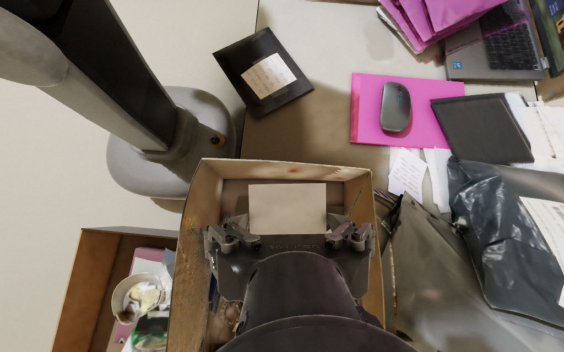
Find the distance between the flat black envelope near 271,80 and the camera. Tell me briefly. About 38.3 cm from the camera.
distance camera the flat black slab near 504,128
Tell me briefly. About 36.9 cm.
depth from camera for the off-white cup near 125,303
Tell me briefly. 45.8 cm or so.
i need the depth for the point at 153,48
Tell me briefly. Approximately 126.6 cm.
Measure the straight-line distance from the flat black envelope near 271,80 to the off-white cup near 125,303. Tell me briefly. Looks like 61.7 cm.
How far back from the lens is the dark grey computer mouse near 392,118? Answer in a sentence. It's roughly 35.2 cm from the lens.
